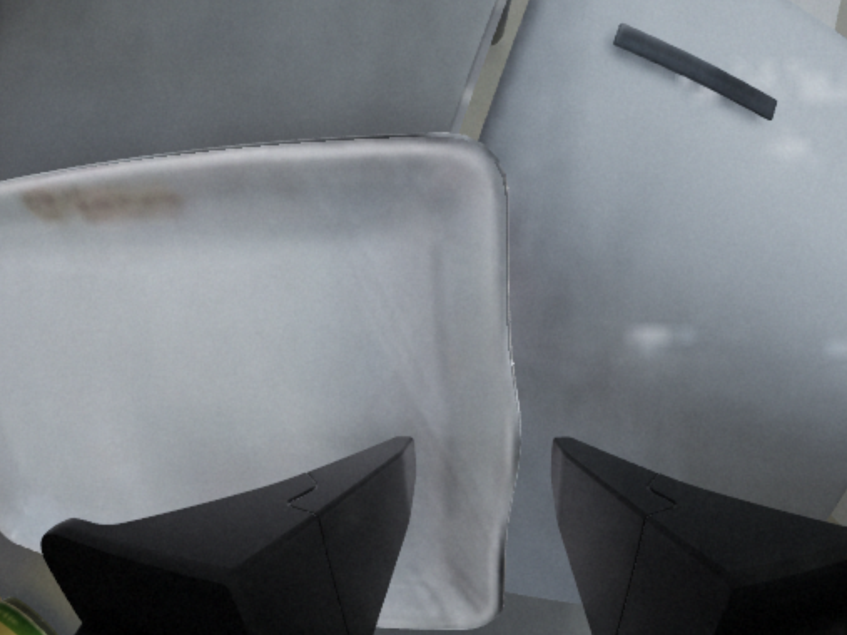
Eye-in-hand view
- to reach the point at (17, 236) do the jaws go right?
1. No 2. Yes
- 1
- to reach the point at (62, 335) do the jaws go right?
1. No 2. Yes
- 1
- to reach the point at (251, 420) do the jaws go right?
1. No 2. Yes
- 1
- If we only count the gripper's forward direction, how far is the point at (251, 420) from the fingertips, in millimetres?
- 10 mm
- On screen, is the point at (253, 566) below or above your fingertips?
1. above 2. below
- 2
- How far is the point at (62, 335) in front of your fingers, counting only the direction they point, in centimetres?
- 0.9 cm
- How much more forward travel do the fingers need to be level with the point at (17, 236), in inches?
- 0.3 in
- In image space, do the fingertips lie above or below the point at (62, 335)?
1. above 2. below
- 2
